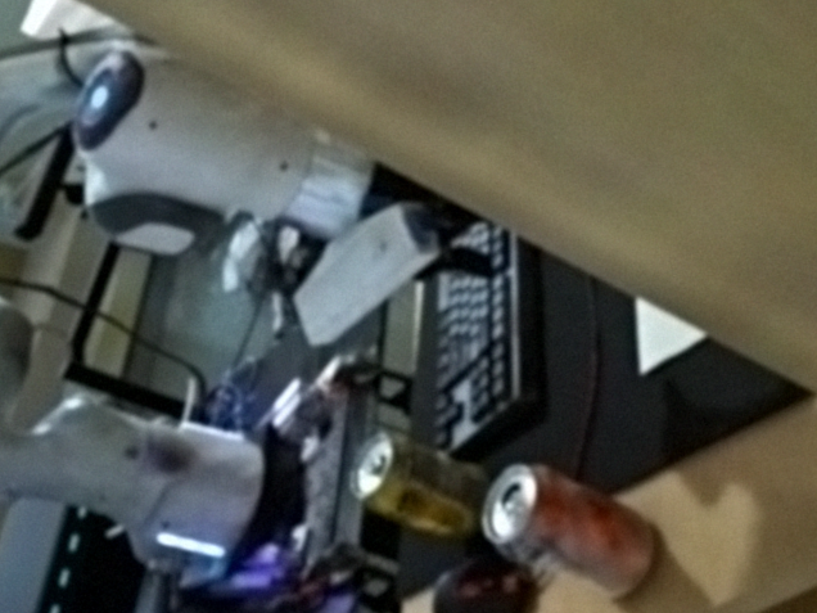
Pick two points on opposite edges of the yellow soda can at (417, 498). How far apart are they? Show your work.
Actual size ≈ 6.4 cm
Edges: (408, 524), (436, 452)
Apparent size = √((436 − 408)² + (524 − 452)²) = 77 px
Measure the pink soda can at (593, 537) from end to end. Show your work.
Actual size ≈ 12.6 cm
Edges: (488, 498), (651, 559)
Apparent size = √((651 − 488)² + (559 − 498)²) = 174 px
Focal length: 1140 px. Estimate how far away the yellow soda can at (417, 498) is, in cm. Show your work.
Depth = focal length × actual size / apparent size = 1140 × 6.4 / 77 = 94.8 cm
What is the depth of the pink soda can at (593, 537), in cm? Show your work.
Depth = focal length × actual size / apparent size = 1140 × 12.6 / 174 = 82.6 cm
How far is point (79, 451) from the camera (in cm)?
122.6
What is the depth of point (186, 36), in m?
0.424
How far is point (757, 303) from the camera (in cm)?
55.0
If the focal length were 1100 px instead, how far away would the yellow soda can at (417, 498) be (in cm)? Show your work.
Depth = focal length × actual size / apparent size = 1100 × 6.4 / 77 = 91.4 cm
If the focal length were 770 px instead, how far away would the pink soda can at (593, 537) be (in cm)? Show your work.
Depth = focal length × actual size / apparent size = 770 × 12.6 / 174 = 55.8 cm
